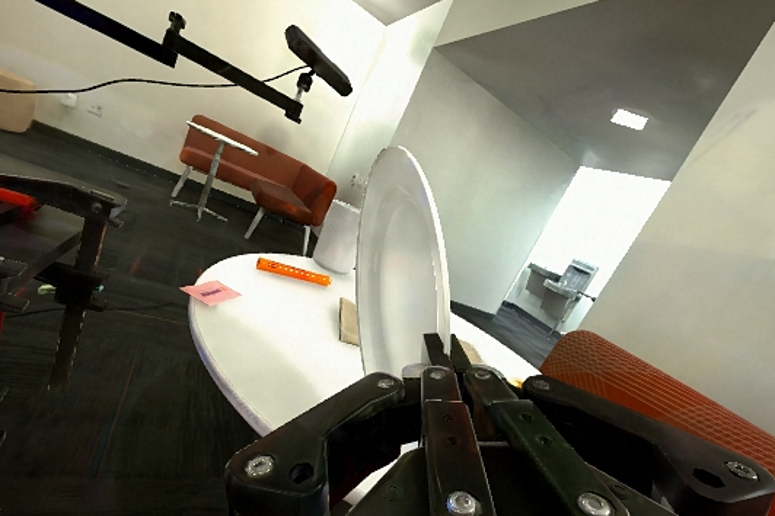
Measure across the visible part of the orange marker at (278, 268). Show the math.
True size: about 9.5 cm
Edge pixels: (256, 262), (317, 279)
Size in pixels = sqrt((317 - 256)^2 + (279 - 262)^2) = 63 px
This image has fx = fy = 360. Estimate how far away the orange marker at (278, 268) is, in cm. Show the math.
Depth = focal length * true size / size in pixels = 360 * 9.5 / 63 = 54.3 cm
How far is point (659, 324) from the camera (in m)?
1.233
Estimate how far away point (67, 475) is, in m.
0.875
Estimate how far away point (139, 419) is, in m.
1.105
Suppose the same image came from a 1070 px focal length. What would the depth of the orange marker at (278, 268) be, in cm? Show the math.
Depth = focal length * true size / size in pixels = 1070 * 9.5 / 63 = 161.3 cm
